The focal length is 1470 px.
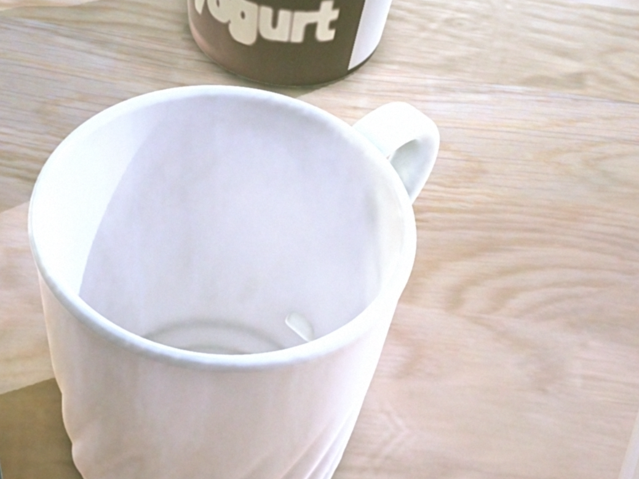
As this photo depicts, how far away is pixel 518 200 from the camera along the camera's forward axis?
457 mm

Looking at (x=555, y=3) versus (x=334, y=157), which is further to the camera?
(x=555, y=3)

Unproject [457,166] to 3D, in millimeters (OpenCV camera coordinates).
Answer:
(43, -23, 464)

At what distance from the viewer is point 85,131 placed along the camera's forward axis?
1.090 feet

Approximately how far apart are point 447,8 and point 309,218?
0.591ft

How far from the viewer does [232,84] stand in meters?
0.479

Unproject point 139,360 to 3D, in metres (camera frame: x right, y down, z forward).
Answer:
(-0.036, 0.024, 0.294)

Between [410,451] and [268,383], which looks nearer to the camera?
[268,383]

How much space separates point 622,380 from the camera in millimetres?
412

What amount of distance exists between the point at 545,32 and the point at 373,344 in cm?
23.0

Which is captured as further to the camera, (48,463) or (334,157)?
(48,463)

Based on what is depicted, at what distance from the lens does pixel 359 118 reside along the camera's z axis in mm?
475

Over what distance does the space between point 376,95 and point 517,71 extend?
52 millimetres

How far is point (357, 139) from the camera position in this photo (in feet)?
1.115

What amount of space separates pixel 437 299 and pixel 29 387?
0.390 feet

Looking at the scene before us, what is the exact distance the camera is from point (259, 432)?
314 mm

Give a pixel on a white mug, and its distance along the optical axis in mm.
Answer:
(264,341), 395 mm

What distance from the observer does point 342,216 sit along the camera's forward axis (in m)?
0.354
